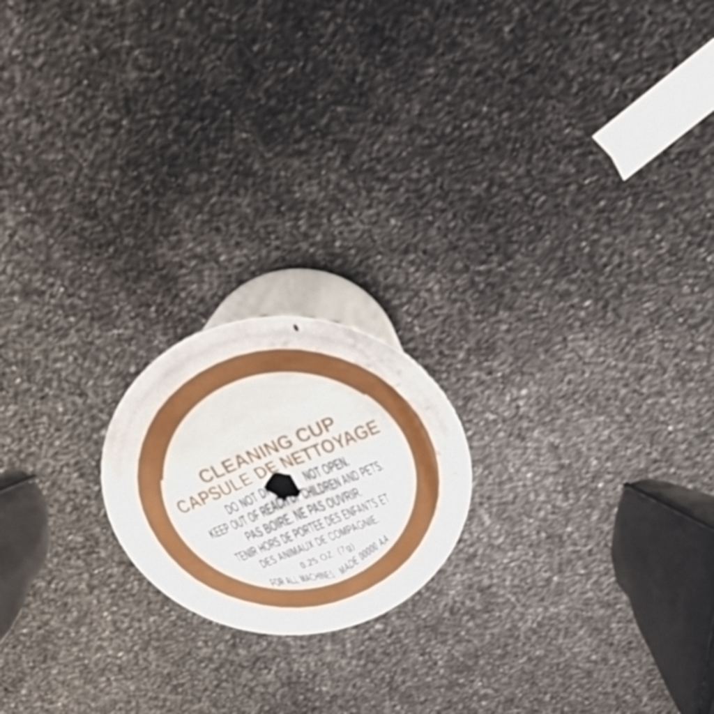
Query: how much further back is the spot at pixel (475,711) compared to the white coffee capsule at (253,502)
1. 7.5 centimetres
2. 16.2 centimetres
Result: 1
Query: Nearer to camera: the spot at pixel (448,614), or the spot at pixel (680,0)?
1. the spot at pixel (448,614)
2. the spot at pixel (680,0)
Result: 2
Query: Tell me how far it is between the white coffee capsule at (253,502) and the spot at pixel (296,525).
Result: 0.7 centimetres
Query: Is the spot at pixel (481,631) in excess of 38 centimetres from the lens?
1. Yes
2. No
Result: 2
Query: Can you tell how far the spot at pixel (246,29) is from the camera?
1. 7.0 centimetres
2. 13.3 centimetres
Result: 2
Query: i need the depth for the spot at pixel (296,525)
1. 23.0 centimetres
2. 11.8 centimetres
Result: 2
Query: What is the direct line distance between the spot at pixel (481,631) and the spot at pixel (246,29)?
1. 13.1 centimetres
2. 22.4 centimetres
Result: 1
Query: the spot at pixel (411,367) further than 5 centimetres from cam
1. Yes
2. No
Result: 1
